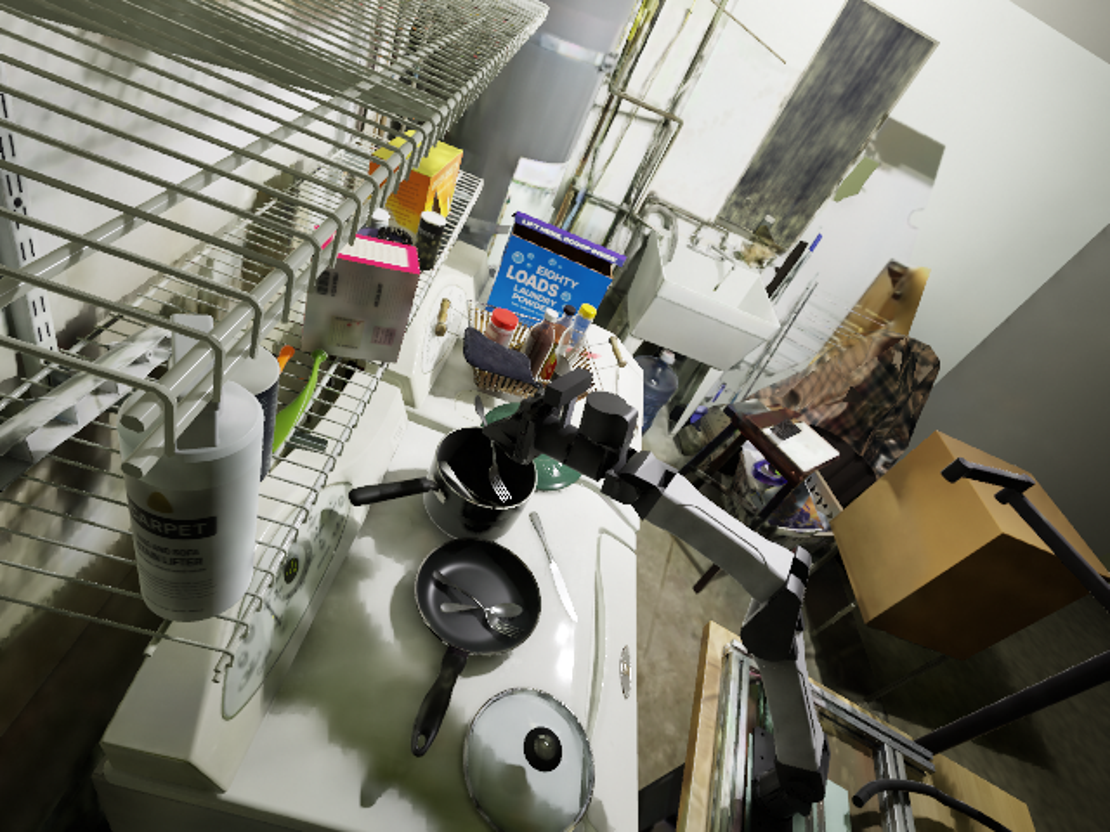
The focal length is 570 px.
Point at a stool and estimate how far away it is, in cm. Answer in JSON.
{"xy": [786, 491], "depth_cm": 206.8}
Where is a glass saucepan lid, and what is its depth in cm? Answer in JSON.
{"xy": [505, 761], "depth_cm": 74.1}
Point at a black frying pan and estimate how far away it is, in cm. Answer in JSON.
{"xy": [510, 576], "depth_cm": 96.8}
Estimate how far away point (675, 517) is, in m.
0.733
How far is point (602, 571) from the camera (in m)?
1.093
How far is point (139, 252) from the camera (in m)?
0.711
